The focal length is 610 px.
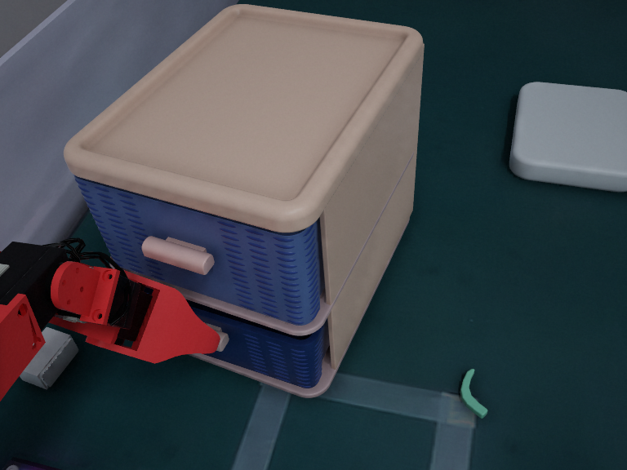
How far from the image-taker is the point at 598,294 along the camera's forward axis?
1.304 ft

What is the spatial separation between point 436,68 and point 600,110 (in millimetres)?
169

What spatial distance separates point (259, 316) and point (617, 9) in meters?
0.59

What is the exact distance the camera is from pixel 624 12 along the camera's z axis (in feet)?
2.20

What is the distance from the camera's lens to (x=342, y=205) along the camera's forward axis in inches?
11.63

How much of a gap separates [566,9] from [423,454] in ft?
1.85

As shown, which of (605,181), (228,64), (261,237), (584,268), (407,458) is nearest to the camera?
(261,237)

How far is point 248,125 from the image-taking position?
12.08 inches

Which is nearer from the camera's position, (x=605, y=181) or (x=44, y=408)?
(x=44, y=408)

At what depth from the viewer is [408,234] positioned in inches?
17.64

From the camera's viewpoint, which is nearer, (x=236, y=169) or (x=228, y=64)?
(x=236, y=169)

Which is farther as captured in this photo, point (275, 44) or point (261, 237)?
point (275, 44)

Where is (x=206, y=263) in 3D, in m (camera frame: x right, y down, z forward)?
(-0.051, 0.013, 0.289)

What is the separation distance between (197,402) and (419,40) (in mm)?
249

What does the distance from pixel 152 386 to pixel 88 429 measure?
4.2 cm

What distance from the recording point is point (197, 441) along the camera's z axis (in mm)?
343

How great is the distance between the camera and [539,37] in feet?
2.11

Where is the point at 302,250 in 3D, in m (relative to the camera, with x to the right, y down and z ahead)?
(-0.005, 0.007, 0.273)

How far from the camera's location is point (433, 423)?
0.34m

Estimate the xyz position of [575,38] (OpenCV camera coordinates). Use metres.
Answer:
(0.276, -0.206, 0.636)

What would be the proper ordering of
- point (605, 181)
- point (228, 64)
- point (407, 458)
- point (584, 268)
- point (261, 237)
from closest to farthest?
1. point (261, 237)
2. point (407, 458)
3. point (228, 64)
4. point (584, 268)
5. point (605, 181)

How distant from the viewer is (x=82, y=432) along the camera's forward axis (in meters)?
0.35

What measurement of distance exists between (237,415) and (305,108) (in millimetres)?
180
